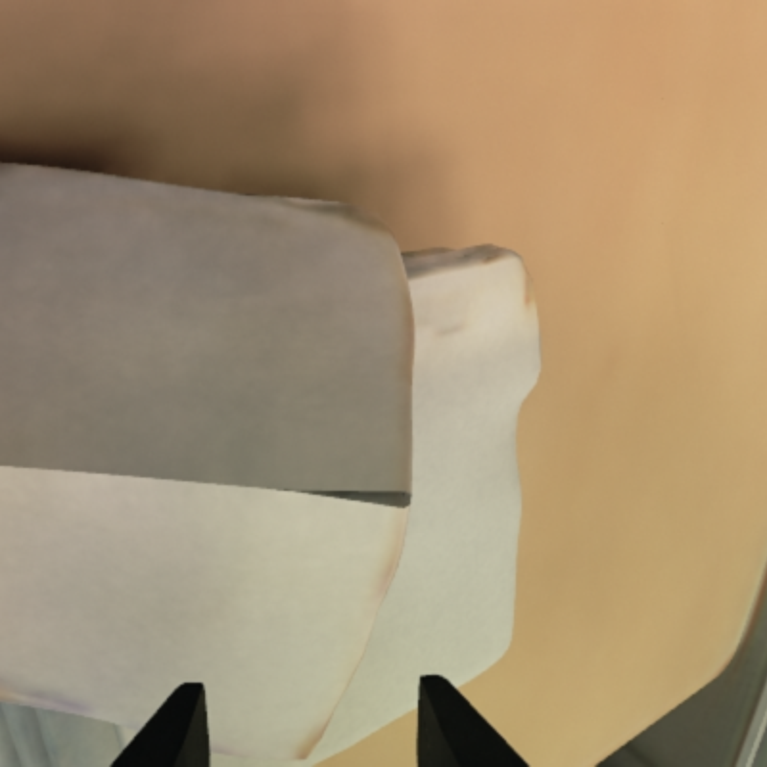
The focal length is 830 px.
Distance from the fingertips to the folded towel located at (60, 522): 88 millimeters.
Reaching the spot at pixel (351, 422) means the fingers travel 9 millimeters to the right, 9 millimeters up and 73 millimeters forward.
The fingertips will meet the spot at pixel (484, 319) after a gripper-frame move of 52 millimeters to the right, 9 millimeters up and 144 millimeters forward.
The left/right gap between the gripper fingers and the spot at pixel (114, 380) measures 40 millimeters to the left.
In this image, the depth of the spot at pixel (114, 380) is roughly 174 millimeters.
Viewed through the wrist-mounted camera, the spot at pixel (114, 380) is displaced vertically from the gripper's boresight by 16 millimeters up.
